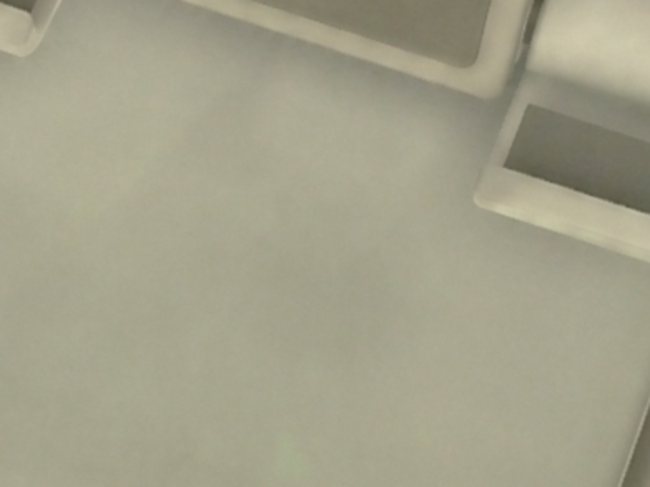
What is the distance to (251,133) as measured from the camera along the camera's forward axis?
39.5cm

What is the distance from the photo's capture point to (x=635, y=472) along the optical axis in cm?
39.5

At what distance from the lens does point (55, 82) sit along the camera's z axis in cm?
39.7

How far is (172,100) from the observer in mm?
396

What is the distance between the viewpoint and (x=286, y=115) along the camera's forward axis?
39.6cm

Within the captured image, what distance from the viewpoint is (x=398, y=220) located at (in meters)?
0.393

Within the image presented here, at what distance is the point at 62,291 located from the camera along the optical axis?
391 mm

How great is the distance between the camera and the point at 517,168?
0.349 m

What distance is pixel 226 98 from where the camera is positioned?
0.396m
